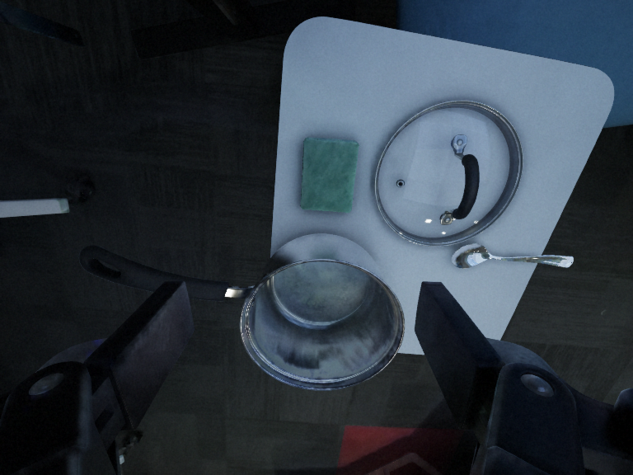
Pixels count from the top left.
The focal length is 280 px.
(1) How far is the black handled steel pot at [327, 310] in front of your fingers, counting only the gripper's forward direction?
Solution: About 9.7 inches along the axis.
(2) What's the depth of the silver spoon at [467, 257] in this frame?
Solution: Close to 14.8 inches.
(3) Is the green sponge at [321, 170] less than 14 inches from where the fingers end? Write 1 for yes and 0 for no.
Solution: 1
(4) is the gripper right of the glass lid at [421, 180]
Write 1 for yes and 0 for no.
Solution: 0
(5) In this picture, the silver spoon is left of the gripper or right?
Solution: Looks like right.
